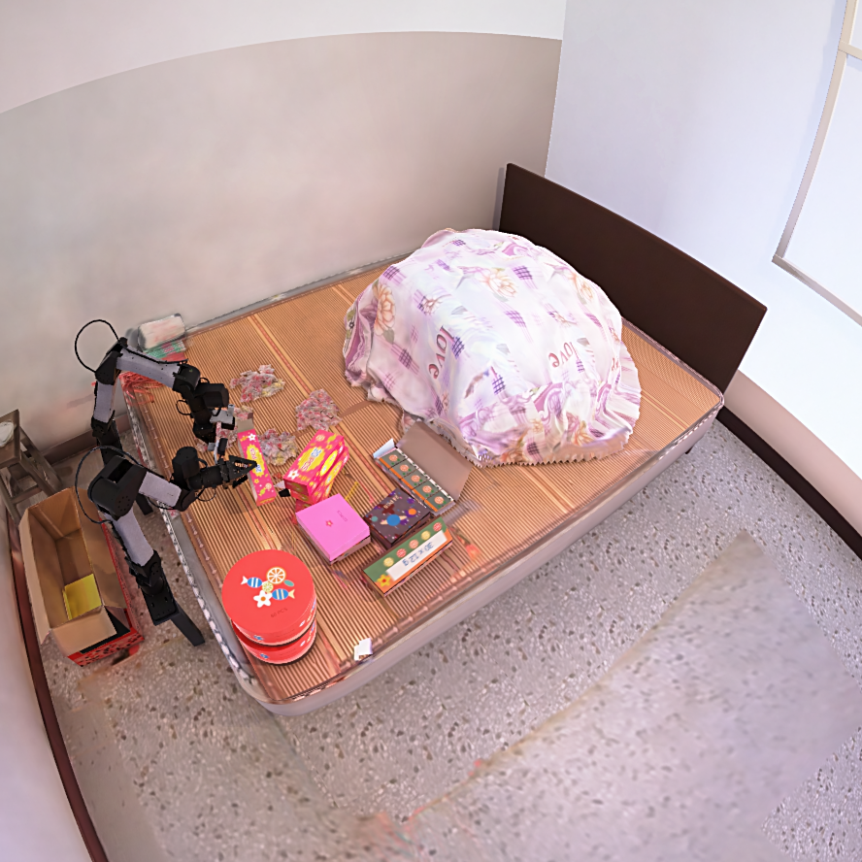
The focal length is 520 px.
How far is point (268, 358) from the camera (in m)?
1.938
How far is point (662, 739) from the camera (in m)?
1.289
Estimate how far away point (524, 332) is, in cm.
148.0
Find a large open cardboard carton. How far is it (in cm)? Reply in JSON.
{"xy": [77, 544], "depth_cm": 170.8}
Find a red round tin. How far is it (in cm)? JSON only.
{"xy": [281, 614], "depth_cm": 99.7}
